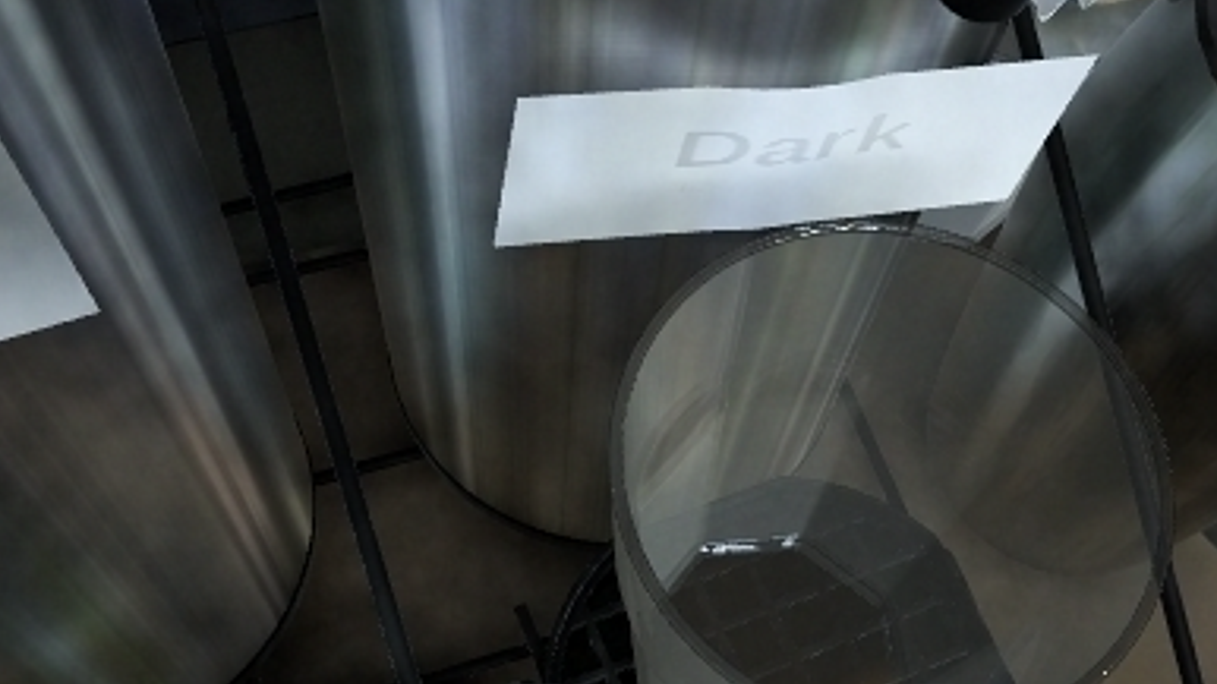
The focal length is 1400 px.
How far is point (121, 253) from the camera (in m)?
0.238
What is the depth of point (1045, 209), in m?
0.349
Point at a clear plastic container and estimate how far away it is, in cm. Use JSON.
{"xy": [953, 474], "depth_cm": 28.8}
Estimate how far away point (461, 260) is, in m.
0.301
